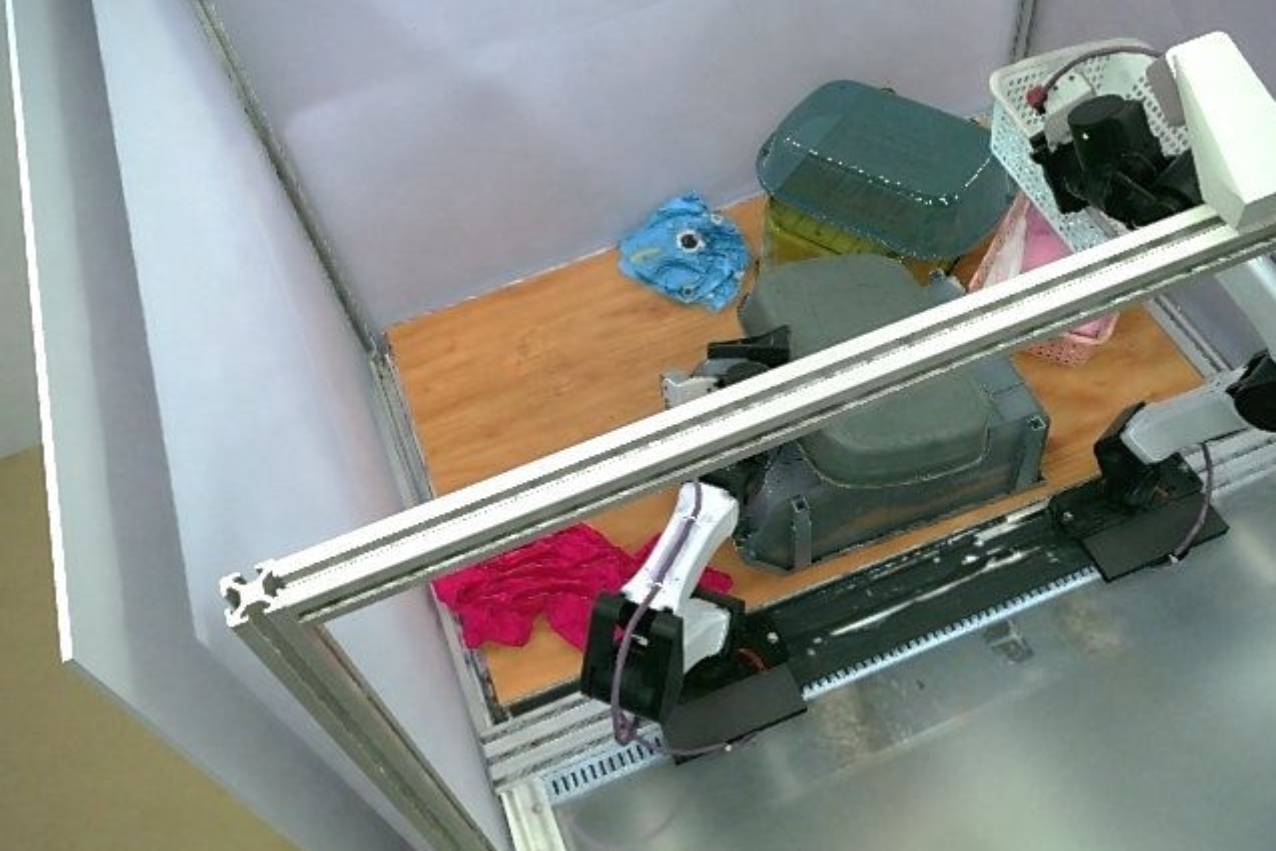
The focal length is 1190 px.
Quick one: is the blue printed cloth seen at (674, 237) under 10 cm wide? (yes/no)
No.
Depth estimate for the teal translucent container seen at (882, 145), please. In cm, please.
171
Estimate how far the teal translucent container seen at (882, 145) lies from the blue printed cloth seen at (674, 237) in the physical scene. In cm, please.
39
